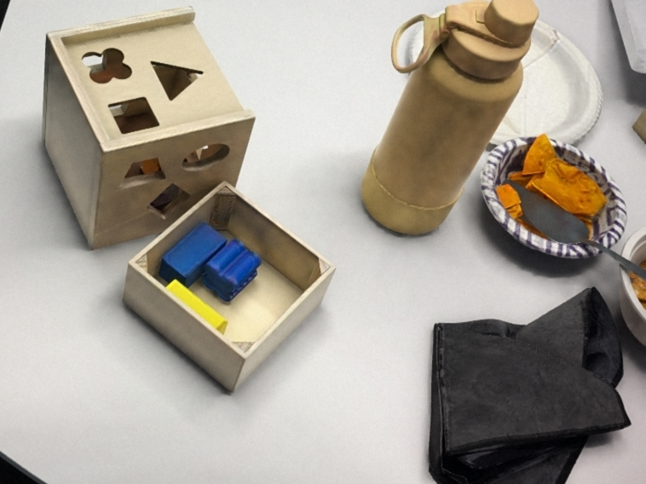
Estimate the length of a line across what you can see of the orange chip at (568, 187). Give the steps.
Actual size ≈ 6.6 cm
Edge pixels: (545, 170), (599, 209)
Apparent size = √((599 − 545)² + (209 − 170)²) = 67 px
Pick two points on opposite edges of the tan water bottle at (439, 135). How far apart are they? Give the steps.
Actual size ≈ 8.8 cm
Edge pixels: (394, 110), (479, 158)
Apparent size = √((479 − 394)² + (158 − 110)²) = 98 px
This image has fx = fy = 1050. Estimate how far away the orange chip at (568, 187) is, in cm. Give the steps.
Depth = focal length × actual size / apparent size = 1050 × 6.6 / 67 = 103.4 cm
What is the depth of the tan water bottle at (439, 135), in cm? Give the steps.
Depth = focal length × actual size / apparent size = 1050 × 8.8 / 98 = 94.3 cm
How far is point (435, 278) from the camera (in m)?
1.008
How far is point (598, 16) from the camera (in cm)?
126.8
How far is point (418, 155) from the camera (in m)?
0.941
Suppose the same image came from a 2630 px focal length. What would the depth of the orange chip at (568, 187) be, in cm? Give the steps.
Depth = focal length × actual size / apparent size = 2630 × 6.6 / 67 = 259.1 cm
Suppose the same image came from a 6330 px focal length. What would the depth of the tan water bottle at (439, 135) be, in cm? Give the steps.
Depth = focal length × actual size / apparent size = 6330 × 8.8 / 98 = 568.4 cm
